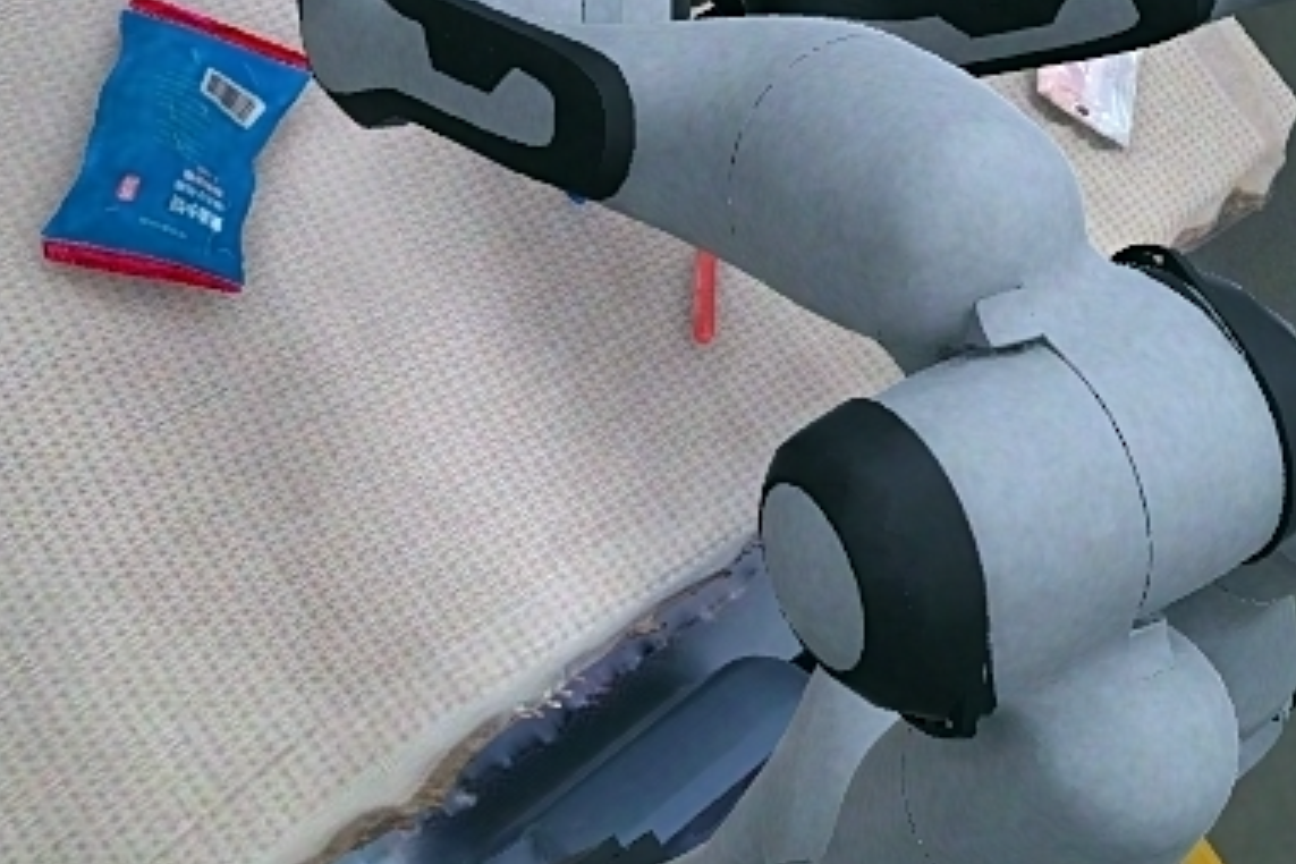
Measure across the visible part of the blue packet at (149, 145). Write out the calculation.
Real size ≈ 10.4 cm
Edges: (92, 126), (254, 180)
Size in pixels = √((254 − 92)² + (180 − 126)²) = 171 px
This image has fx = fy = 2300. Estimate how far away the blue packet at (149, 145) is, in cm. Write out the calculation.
Distance = focal length × real size ÷ size in pixels = 2300 × 10.4 ÷ 171 = 139.9 cm
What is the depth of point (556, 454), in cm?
147.7
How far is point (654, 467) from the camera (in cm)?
150.3
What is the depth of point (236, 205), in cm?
142.5
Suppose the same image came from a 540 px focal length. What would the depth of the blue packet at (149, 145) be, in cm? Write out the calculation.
Distance = focal length × real size ÷ size in pixels = 540 × 10.4 ÷ 171 = 32.8 cm
